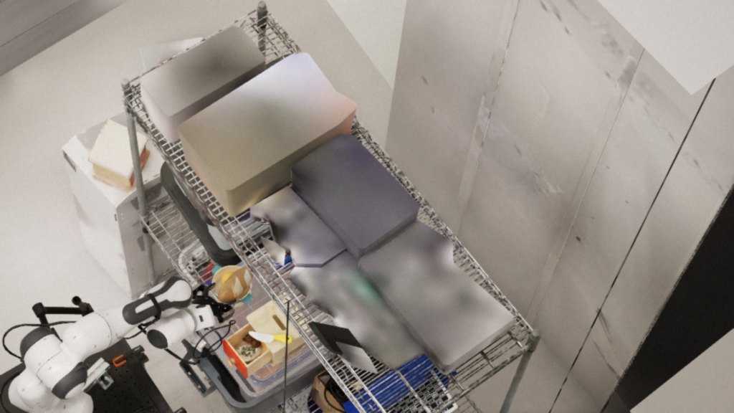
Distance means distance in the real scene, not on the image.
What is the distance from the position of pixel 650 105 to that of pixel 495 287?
673 millimetres

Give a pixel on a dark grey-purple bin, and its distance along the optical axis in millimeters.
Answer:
(329, 172), 4453 millimeters

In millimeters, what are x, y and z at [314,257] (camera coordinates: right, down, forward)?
(-148, 144, 4418)

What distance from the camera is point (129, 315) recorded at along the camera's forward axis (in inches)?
174.29

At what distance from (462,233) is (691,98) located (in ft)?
6.543

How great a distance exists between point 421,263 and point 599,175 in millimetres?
808

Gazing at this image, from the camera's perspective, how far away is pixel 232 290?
4838 millimetres

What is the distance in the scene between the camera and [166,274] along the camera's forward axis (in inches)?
233.01

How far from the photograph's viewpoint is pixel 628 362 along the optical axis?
18.000ft

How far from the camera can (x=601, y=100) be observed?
4.632 metres

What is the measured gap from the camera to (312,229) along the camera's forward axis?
14.621 feet

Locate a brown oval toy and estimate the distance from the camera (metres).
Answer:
(227, 289), 4.833 metres

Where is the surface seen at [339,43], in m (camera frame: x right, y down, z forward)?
(-0.116, -0.685, 6.591)

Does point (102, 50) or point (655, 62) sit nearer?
point (655, 62)

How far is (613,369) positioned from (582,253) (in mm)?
557

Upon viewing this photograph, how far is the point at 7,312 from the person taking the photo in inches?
234.69

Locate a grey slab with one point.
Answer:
(297,222)

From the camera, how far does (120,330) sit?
4424mm

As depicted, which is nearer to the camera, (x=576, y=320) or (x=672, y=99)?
(x=672, y=99)

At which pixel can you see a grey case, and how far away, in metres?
[417,264], 4.392 metres

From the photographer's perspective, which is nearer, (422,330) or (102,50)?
(422,330)

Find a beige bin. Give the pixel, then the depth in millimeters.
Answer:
(282, 120), 4438 millimeters
